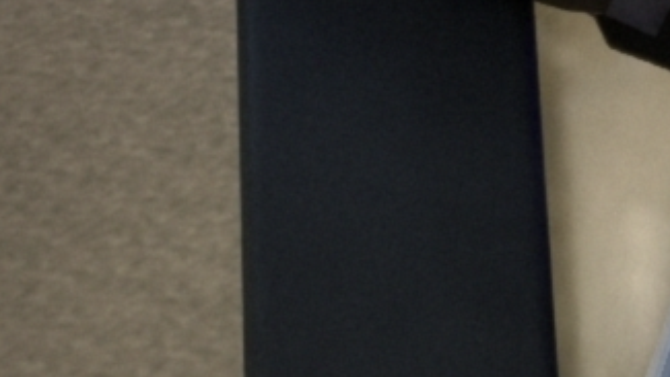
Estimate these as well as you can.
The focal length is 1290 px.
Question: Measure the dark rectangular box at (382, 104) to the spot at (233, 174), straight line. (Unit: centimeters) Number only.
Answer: 81.4

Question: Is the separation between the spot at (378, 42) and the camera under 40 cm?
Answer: yes

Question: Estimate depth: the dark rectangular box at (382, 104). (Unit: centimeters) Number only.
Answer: 31.5

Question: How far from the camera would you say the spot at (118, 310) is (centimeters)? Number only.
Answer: 110.0

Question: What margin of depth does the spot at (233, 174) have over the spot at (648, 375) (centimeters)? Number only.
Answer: 78.7

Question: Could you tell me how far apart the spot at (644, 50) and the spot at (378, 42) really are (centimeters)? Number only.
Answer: 8.8

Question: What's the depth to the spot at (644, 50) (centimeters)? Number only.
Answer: 36.2

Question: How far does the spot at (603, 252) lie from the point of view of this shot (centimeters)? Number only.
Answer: 35.3

